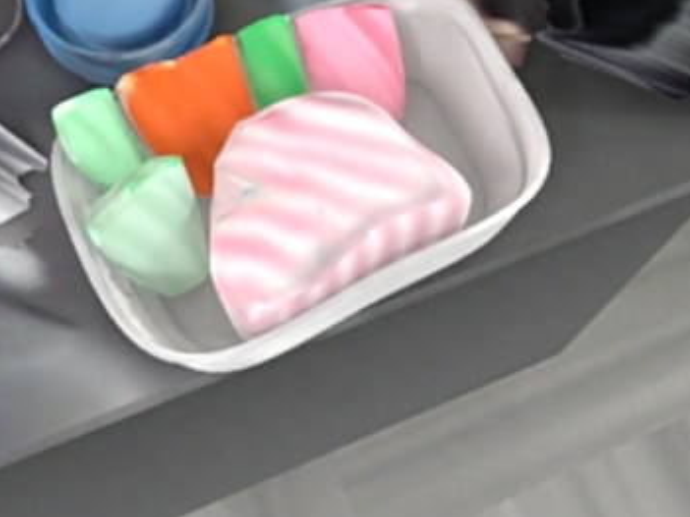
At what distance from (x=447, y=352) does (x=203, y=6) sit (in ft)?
1.122

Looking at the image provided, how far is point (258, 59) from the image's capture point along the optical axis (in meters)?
0.430

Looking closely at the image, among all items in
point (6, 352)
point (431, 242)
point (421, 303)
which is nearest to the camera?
point (431, 242)

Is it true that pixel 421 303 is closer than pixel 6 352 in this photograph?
No

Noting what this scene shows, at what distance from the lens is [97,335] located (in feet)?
1.566

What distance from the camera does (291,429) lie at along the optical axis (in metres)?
0.764

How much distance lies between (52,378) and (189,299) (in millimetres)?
72

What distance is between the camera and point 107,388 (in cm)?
46.9

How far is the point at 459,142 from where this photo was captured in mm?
507

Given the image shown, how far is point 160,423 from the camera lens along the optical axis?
0.563 metres

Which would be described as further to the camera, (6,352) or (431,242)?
(6,352)

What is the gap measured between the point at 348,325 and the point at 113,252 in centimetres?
13.0

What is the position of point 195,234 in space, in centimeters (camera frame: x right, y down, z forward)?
(-6.5, -1.1, 43.5)

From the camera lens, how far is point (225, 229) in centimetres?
40.4

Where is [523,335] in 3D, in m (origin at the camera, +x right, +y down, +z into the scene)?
(0.155, 0.065, 0.804)

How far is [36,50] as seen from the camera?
52.7cm

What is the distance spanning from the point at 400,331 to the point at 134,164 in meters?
0.213
